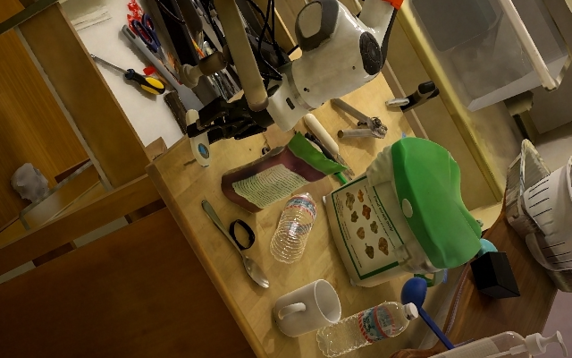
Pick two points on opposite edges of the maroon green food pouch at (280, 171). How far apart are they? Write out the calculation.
Real span ~ 8.7 cm
Opposite edges: (270, 150), (291, 193)
Apparent span = sqrt((291 - 270)**2 + (193 - 150)**2) = 48 px
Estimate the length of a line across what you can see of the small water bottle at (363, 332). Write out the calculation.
Real span ~ 5.9 cm
Opposite edges: (357, 313), (368, 344)
Apparent span = sqrt((368 - 357)**2 + (344 - 313)**2) = 33 px
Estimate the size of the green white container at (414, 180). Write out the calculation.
Real span ~ 28.3 cm
Opposite edges: (375, 158), (431, 287)
Apparent span = sqrt((431 - 375)**2 + (287 - 158)**2) = 141 px
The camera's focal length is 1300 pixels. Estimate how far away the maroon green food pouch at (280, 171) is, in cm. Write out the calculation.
Distance = focal length * real span / apparent span = 1300 * 8.7 / 48 = 235.6 cm
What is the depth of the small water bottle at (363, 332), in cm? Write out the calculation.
Distance = focal length * real span / apparent span = 1300 * 5.9 / 33 = 232.4 cm
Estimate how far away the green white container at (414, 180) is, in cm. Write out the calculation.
Distance = focal length * real span / apparent span = 1300 * 28.3 / 141 = 260.9 cm
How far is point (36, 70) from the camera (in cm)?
350.7
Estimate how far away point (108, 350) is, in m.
2.437
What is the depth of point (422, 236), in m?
2.458
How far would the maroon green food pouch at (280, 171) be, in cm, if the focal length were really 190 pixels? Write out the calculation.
Distance = focal length * real span / apparent span = 190 * 8.7 / 48 = 34.4 cm
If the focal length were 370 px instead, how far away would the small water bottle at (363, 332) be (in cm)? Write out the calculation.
Distance = focal length * real span / apparent span = 370 * 5.9 / 33 = 66.2 cm
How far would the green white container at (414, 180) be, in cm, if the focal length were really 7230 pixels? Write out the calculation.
Distance = focal length * real span / apparent span = 7230 * 28.3 / 141 = 1451.1 cm
